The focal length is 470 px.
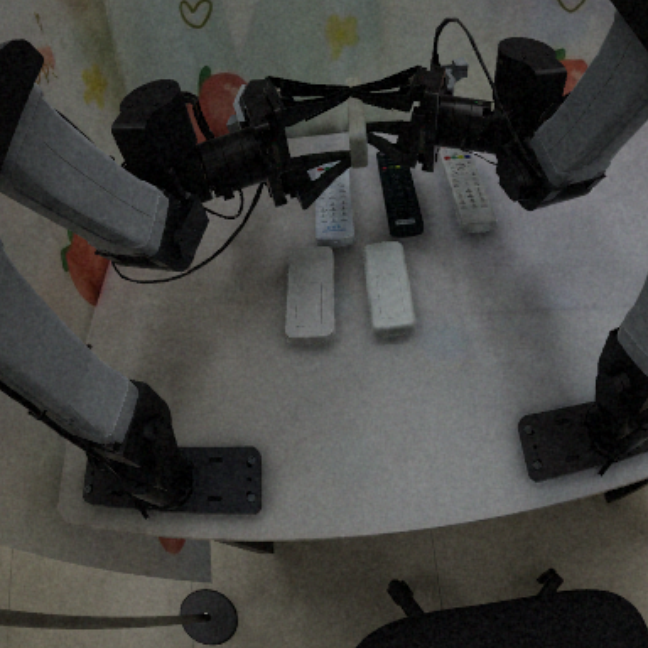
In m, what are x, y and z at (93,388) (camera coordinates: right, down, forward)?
(-0.160, 0.050, 0.305)

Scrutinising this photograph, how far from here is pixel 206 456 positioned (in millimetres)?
466

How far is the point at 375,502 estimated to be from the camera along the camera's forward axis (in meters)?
0.435

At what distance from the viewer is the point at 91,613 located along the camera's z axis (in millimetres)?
1026

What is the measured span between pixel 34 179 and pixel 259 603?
1.108 m

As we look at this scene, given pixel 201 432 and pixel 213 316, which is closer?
pixel 201 432

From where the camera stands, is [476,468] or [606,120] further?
[476,468]

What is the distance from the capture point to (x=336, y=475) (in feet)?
1.492

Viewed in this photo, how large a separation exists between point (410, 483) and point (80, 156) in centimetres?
39.3

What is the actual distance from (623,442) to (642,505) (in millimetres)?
909

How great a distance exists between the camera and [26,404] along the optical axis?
0.870 ft

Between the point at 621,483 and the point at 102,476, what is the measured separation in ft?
1.756

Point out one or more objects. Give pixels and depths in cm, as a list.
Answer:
- black remote [410, 220]: 59.0 cm
- grey remote [353, 110]: 43.8 cm
- white remote [471, 194]: 59.5 cm

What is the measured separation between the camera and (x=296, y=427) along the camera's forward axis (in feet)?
1.595

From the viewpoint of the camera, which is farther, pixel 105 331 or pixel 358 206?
pixel 358 206

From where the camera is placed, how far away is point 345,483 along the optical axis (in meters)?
0.449

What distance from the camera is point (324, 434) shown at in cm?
47.9

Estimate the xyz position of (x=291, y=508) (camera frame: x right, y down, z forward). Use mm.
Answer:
(-35, 182, 442)
